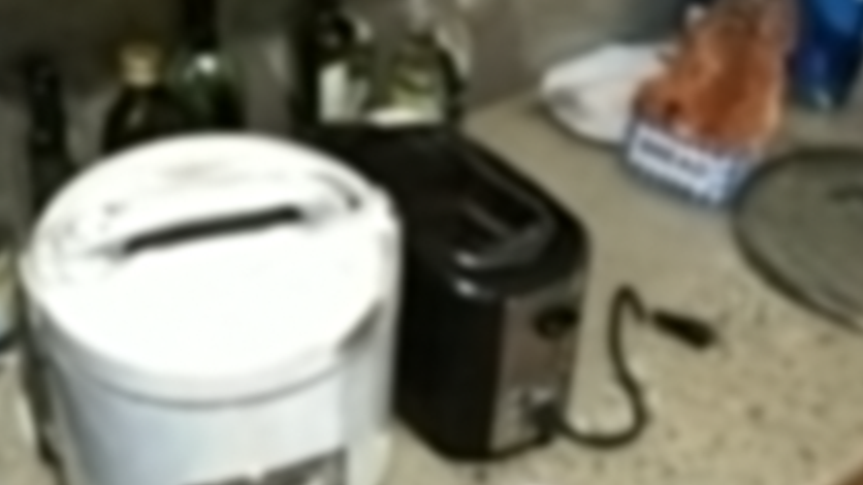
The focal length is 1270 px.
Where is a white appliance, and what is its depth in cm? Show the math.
Pixel: (162, 374)
Edge pixels: (20, 348), (394, 360)
Apparent size = √((394 - 20)² + (360 - 348)²) = 374 px
Actual size ≈ 25.7 cm
Depth = focal length · actual size / apparent size = 1270 · 25.7 / 374 = 87.3 cm
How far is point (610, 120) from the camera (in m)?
1.476
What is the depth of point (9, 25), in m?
1.074
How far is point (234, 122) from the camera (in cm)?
117.7
